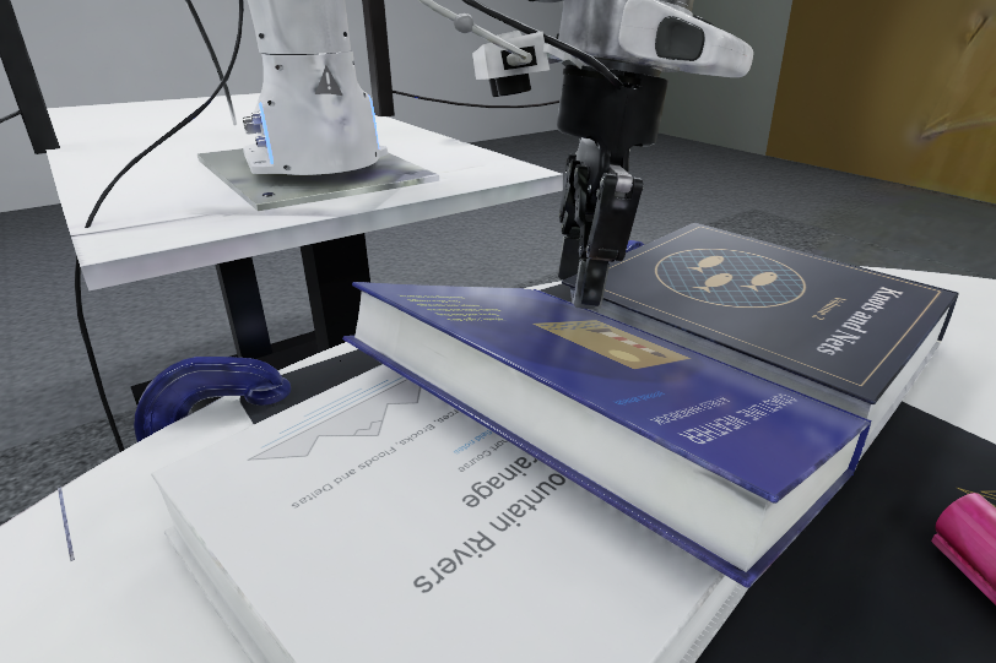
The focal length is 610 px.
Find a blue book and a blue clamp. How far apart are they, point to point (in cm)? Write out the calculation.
Blue book: pixel (723, 450), depth ≈ 24.5 cm
Blue clamp: pixel (161, 392), depth ≈ 40.3 cm
Difference across the image ≈ 32.4 cm
Depth difference = 40.3 - 24.5 = 15.8 cm
Distance = sqrt(difference across the image^2 + depth difference^2) = sqrt(32.4^2 + 15.8^2) = 36.0 cm
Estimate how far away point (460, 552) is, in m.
0.259
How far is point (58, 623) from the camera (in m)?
0.274
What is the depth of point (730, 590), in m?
0.282
